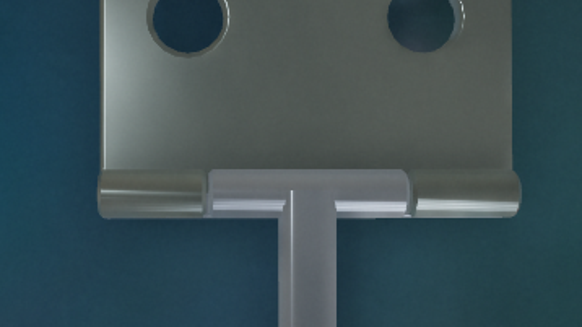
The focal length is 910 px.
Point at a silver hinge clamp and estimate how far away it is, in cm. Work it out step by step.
Location: (169, 134)
Opposite edges: (100, 214), (513, 214)
Size in pixels = 513 − 100 = 413 px
Real size ≈ 5.4 cm
Distance = focal length × real size / size in pixels = 910 × 5.4 / 413 = 11.9 cm
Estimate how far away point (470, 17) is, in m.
0.120
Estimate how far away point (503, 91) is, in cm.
12.0
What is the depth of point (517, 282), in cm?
15.1
